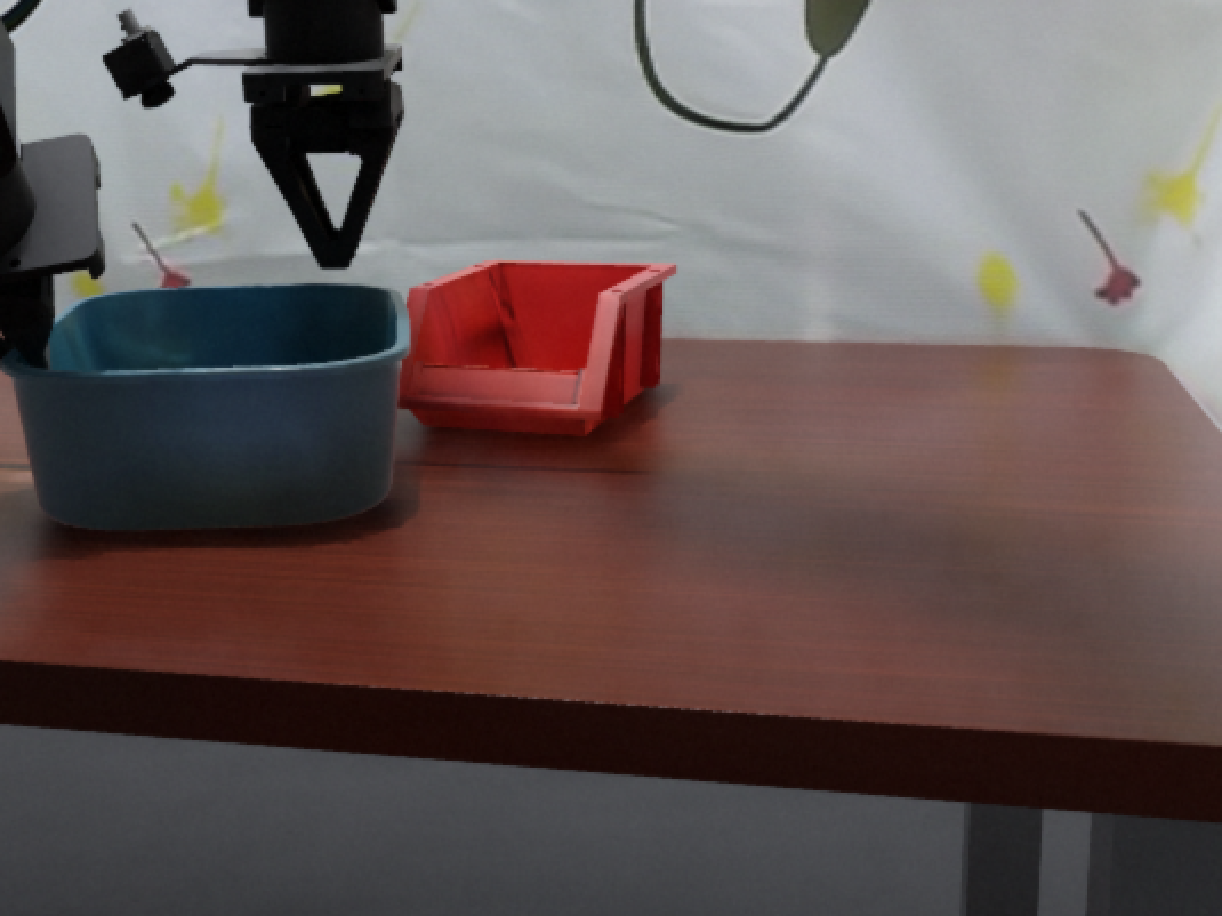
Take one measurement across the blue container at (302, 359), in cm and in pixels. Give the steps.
True size ≈ 14.9 cm
Edges: (18, 412), (397, 401)
Apparent size = √((397 − 18)² + (412 − 401)²) = 379 px
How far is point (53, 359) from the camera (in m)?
0.732
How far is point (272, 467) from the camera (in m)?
0.637
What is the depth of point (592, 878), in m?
1.872
